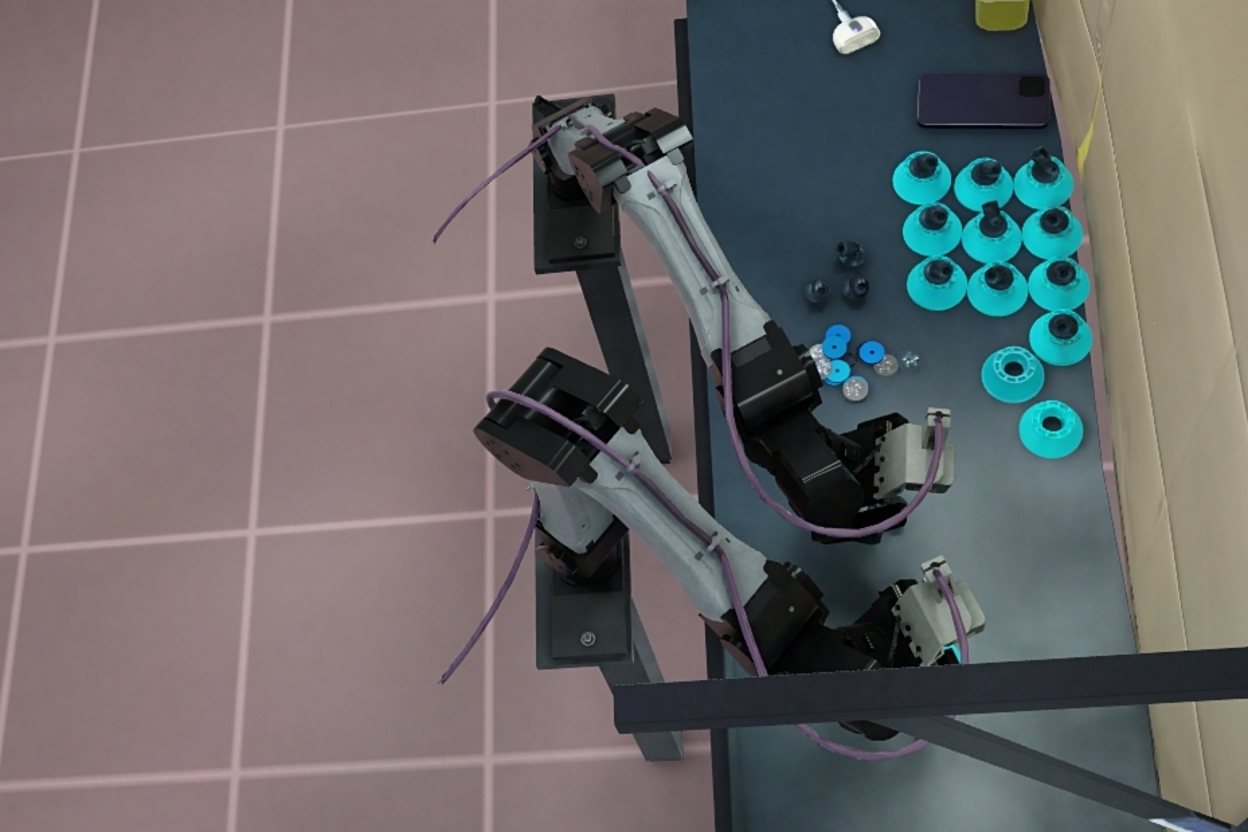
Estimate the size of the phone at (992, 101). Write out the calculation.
Actual span ≈ 14.4 cm
Endpoints: (917, 101), (1050, 101)
Apparent span = 1050 - 917 = 133 px
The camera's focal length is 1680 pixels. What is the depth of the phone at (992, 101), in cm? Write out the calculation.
Depth = focal length * actual span / apparent span = 1680 * 14.4 / 133 = 181.9 cm
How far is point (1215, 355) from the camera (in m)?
1.30
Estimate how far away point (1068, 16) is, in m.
1.79
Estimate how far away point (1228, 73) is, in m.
1.22
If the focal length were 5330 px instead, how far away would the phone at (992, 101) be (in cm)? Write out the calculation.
Depth = focal length * actual span / apparent span = 5330 * 14.4 / 133 = 577.1 cm
